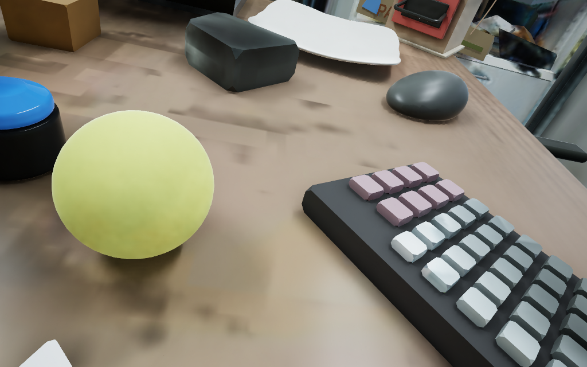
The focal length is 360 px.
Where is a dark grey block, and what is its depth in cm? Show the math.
Location: (209, 50)
Opposite edges: (185, 35), (291, 77)
Apparent span = √((291 - 185)² + (77 - 35)²) = 114 px
Physical span ≈ 11.2 cm
Distance from the camera = focal length · physical span / apparent span = 360 · 11.2 / 114 = 35.4 cm
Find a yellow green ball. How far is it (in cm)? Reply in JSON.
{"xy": [102, 174], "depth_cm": 12.9}
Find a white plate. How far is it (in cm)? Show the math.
Location: (297, 19)
Opposite edges: (257, 14), (399, 54)
Apparent span = √((399 - 257)² + (54 - 14)²) = 148 px
Physical span ≈ 21.2 cm
Distance from the camera = focal length · physical span / apparent span = 360 · 21.2 / 148 = 51.6 cm
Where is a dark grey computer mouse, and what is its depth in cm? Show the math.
Location: (410, 90)
Opposite edges: (385, 95), (468, 95)
Apparent span = 468 - 385 = 83 px
Physical span ≈ 9.4 cm
Distance from the camera = focal length · physical span / apparent span = 360 · 9.4 / 83 = 40.8 cm
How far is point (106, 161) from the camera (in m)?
0.13
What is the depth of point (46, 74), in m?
0.28
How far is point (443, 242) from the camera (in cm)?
20.0
